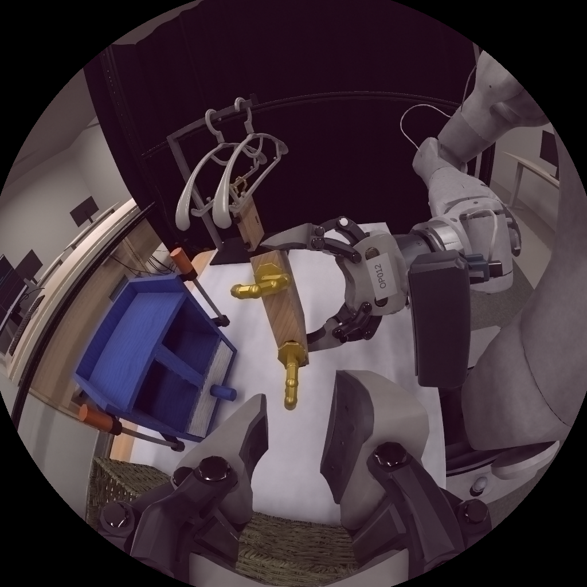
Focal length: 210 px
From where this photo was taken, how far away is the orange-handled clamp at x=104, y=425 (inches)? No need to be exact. 4 inches
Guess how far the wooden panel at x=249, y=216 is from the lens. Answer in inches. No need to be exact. 19 inches
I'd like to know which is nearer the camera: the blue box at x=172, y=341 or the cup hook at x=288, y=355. the cup hook
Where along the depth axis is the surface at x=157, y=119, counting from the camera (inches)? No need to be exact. 38 inches
